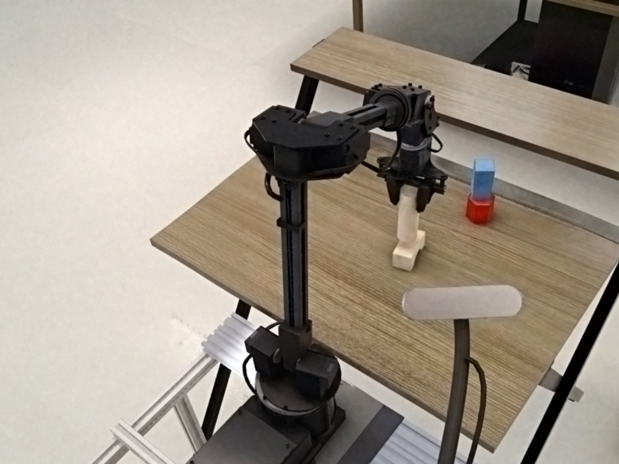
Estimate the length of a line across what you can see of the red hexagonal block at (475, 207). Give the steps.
Physical span ≈ 4.2 cm
Endpoints: (466, 206), (492, 209)
Span in pixels = sqrt((492 - 466)^2 + (209 - 206)^2) = 26 px
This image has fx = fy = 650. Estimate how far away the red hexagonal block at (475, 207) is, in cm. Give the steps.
Depth = focal length * physical span / span in pixels = 650 * 4.2 / 26 = 105.0 cm
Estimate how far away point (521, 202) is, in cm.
106.4
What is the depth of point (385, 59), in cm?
116.6
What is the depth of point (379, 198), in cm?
111.0
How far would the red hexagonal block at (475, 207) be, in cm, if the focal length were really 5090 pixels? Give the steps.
Depth = focal length * physical span / span in pixels = 5090 * 4.2 / 26 = 822.2 cm
